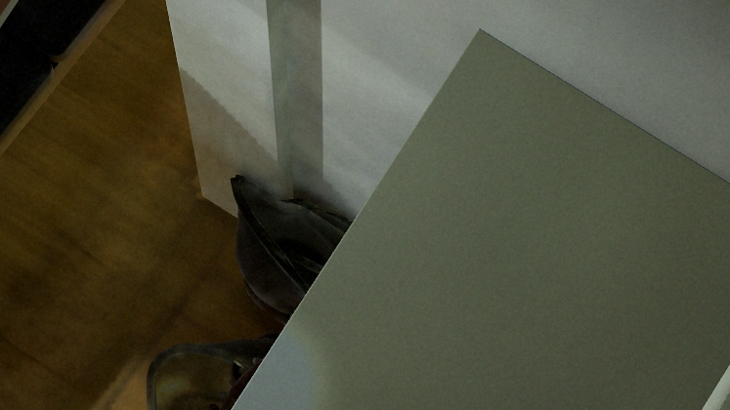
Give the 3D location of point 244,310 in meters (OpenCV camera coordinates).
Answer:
(-0.139, 0.123, 4.139)

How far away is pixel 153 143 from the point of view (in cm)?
417.5

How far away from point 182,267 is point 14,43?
0.52 metres

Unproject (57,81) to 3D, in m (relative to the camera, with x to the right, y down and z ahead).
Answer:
(-0.328, -0.132, 3.815)

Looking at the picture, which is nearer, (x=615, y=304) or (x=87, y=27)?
(x=615, y=304)

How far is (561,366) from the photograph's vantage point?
105.68 inches

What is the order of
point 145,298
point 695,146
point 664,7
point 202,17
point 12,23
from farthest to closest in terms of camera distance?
point 145,298
point 12,23
point 202,17
point 695,146
point 664,7

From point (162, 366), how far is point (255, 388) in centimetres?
117.4

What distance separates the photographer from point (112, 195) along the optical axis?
4.16m

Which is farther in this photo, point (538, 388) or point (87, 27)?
point (87, 27)

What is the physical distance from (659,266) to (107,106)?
1580mm

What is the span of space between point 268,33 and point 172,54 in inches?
43.61

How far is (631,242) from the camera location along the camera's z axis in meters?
2.70

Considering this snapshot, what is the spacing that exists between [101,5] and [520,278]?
3.691 feet

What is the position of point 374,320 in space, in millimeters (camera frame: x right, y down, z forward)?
(7, 87, 2689)

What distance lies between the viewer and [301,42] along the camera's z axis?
124.91 inches

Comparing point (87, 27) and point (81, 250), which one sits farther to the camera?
point (81, 250)

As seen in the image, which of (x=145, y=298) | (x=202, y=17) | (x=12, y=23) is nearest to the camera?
(x=202, y=17)

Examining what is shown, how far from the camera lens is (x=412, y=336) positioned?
2687 mm

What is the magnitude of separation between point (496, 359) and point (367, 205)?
0.15 m

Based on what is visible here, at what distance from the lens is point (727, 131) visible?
257.4 centimetres

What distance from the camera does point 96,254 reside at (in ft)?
13.62

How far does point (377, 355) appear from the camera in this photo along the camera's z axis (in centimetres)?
268.4
